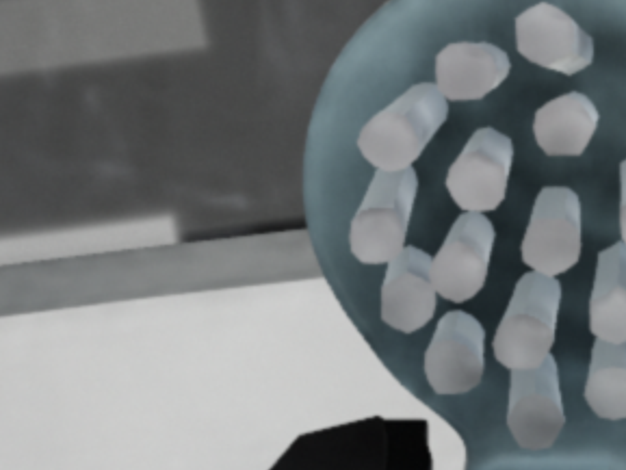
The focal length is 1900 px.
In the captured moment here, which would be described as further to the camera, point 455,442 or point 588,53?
point 455,442

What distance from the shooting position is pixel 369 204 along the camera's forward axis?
0.143m

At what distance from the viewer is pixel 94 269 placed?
243 mm

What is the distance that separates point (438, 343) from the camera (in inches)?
5.65

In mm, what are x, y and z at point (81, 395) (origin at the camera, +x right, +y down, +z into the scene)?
(-31, 21, 256)

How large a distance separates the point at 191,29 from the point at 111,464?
2.52 inches

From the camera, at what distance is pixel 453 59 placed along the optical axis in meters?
0.139

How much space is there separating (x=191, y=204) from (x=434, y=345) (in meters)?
0.099

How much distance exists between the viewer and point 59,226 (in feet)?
0.793

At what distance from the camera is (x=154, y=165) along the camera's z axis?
0.237m

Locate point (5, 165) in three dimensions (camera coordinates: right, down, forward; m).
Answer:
(-0.038, -0.008, 0.239)

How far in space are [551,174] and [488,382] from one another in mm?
18

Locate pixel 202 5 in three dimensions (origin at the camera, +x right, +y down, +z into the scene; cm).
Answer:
(-1.3, -2.7, 22.9)

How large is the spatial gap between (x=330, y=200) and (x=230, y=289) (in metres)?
0.093

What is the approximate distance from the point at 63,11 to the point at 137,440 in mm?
61

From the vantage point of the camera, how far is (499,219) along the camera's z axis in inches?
6.08

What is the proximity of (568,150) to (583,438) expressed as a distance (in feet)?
0.101

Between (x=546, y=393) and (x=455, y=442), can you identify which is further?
(x=455, y=442)

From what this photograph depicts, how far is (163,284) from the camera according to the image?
24.3cm

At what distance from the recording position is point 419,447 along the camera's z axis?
0.539 feet
